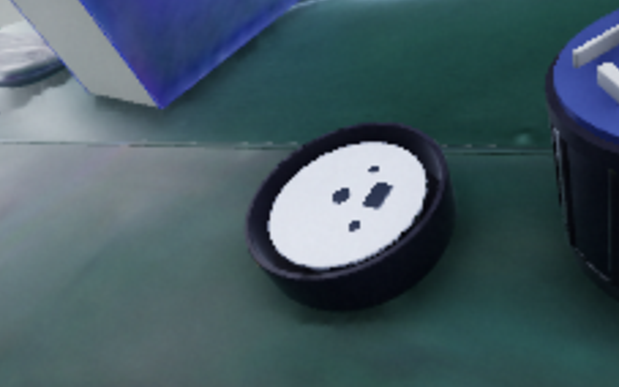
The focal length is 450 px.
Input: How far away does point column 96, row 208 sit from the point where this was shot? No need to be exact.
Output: About 24 centimetres.
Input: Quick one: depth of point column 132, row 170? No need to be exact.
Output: About 26 centimetres.
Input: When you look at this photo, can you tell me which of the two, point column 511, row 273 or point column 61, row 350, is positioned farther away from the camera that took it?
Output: Point column 61, row 350.
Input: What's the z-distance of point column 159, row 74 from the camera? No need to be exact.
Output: About 29 centimetres.
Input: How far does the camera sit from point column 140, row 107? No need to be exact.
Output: About 33 centimetres.
